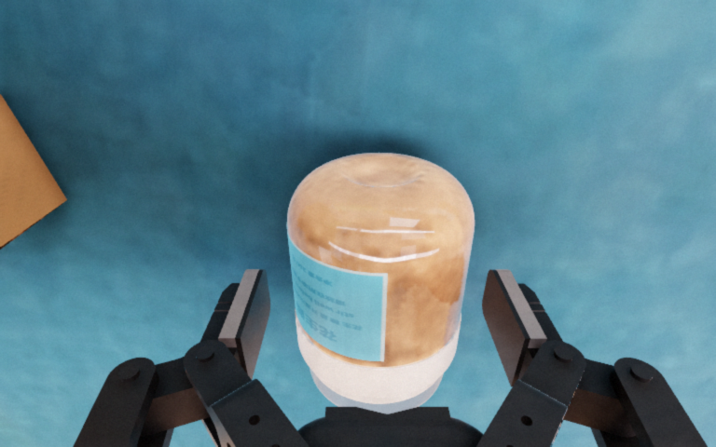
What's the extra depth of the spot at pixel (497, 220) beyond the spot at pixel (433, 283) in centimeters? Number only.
6.5
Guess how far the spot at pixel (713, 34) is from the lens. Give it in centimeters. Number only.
15.6
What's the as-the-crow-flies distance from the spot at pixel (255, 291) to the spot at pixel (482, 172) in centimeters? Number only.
11.4
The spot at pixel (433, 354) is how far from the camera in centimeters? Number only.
15.2
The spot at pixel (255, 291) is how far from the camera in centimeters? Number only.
13.9
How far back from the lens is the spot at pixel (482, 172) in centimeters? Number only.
18.5
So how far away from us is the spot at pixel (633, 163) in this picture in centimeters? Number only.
18.2
